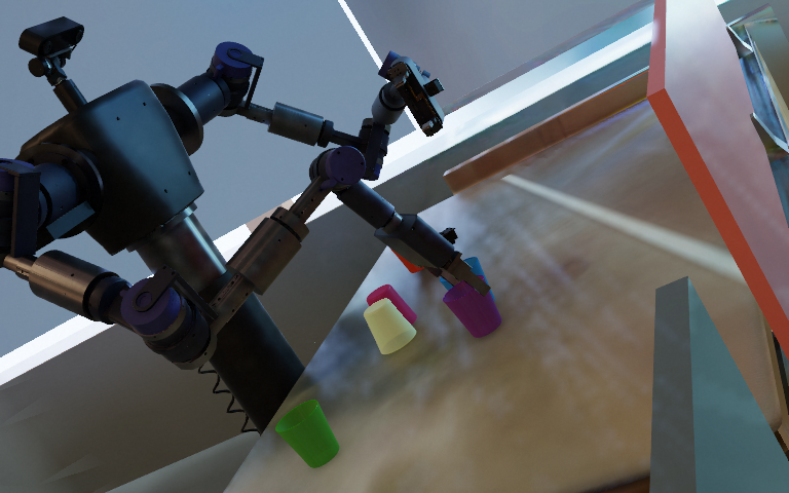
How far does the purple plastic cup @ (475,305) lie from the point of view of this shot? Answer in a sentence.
It's 1.56 meters away.
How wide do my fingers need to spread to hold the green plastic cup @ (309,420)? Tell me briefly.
0.07 meters wide.
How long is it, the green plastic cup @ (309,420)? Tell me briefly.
Best guess, 0.11 meters.
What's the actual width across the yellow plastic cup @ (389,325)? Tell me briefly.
Close to 0.07 meters.
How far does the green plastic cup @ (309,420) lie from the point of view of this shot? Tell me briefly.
Looks like 1.46 meters.
